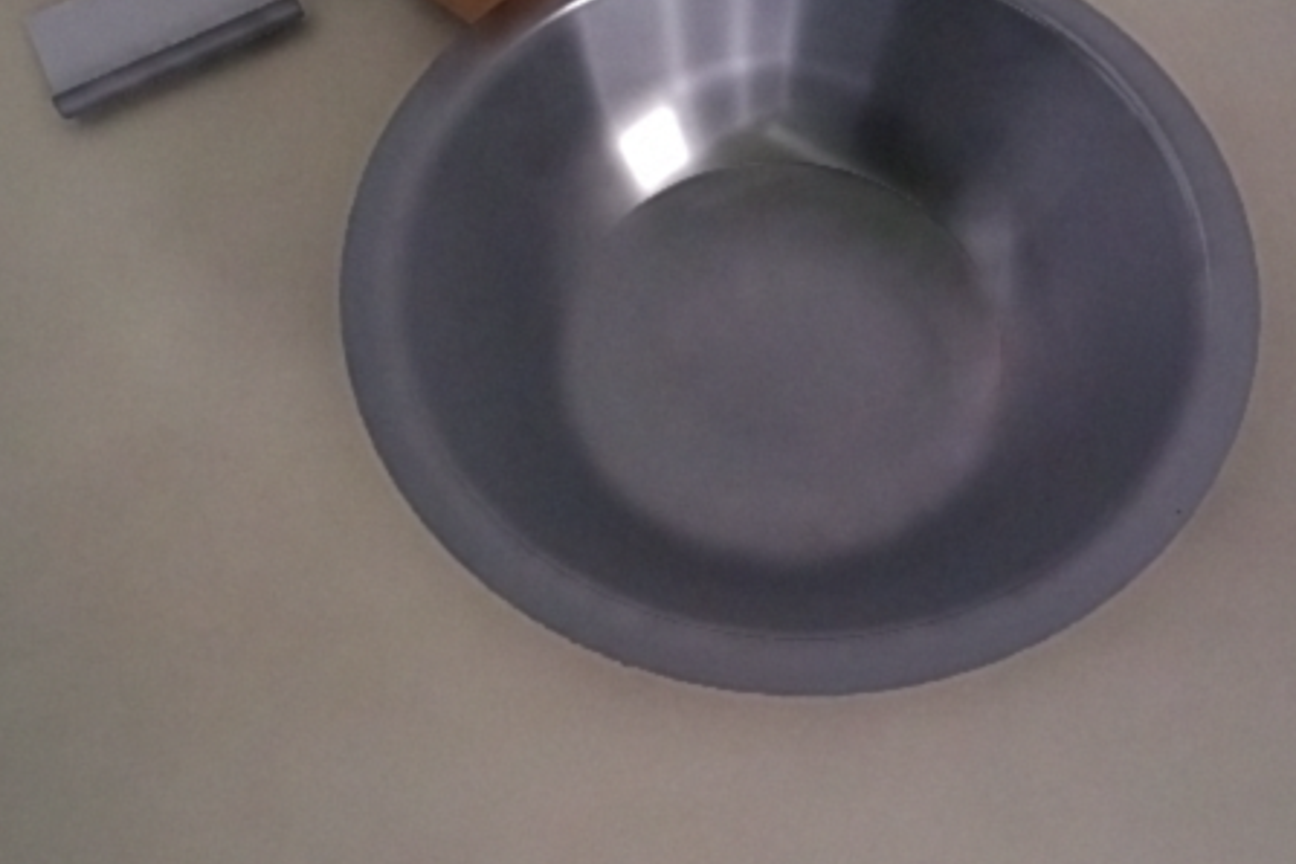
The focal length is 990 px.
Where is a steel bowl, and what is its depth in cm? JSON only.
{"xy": [726, 201], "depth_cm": 25.2}
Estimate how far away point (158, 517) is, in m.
0.227
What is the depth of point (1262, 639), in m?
0.206
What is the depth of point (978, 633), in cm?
15.8
